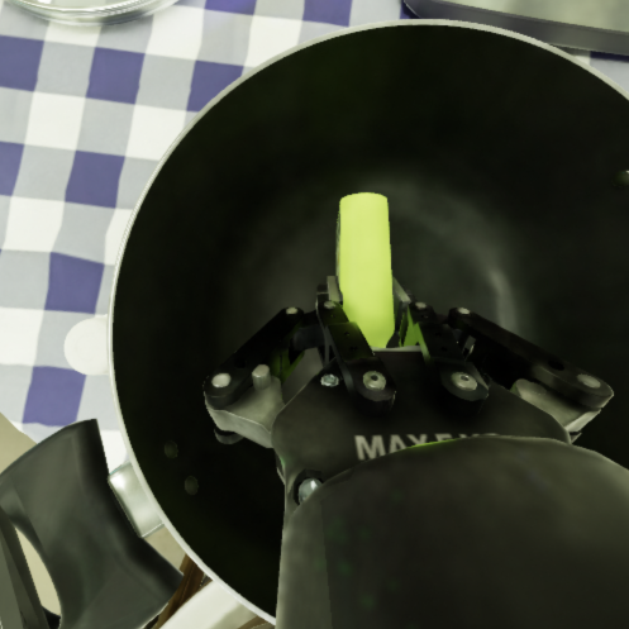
<question>Need depth of pixel 403,377 from the camera. Give it in meters.</question>
<answer>0.086</answer>
<question>Quick one: depth of the green bottle @ 365,305? Give it in meters.</question>
<answer>0.134</answer>
<question>how far is it pixel 389,356 to the green bottle @ 365,305
Give it in meters.</question>
<answer>0.043</answer>
<question>Which lies at a shorter distance from the camera: pixel 242,342 or pixel 442,487?</question>
<answer>pixel 442,487</answer>
<question>Tell me: pixel 389,356 or pixel 130,62, which is nearer the camera?</question>
<answer>pixel 389,356</answer>
<question>What's the camera depth reading for pixel 82,281? Give it in meters.</question>
<answer>0.200</answer>
<question>I need the actual distance from pixel 242,342 to pixel 82,281, not the on-screen one. Give it in meters.</question>
<answer>0.136</answer>
<question>What is the depth value of pixel 582,356? Give it in meters.</question>
<answer>0.152</answer>
